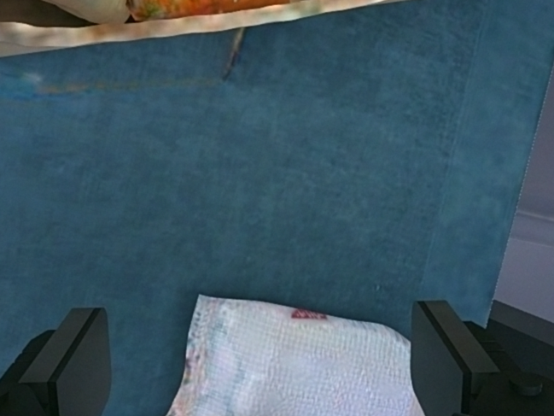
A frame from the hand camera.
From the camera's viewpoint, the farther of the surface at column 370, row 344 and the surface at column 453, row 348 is the surface at column 370, row 344.
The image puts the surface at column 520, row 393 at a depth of 11 centimetres.
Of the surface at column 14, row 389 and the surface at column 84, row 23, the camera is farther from the surface at column 84, row 23.
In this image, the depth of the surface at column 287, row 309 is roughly 34 centimetres.
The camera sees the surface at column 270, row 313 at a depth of 34 centimetres.
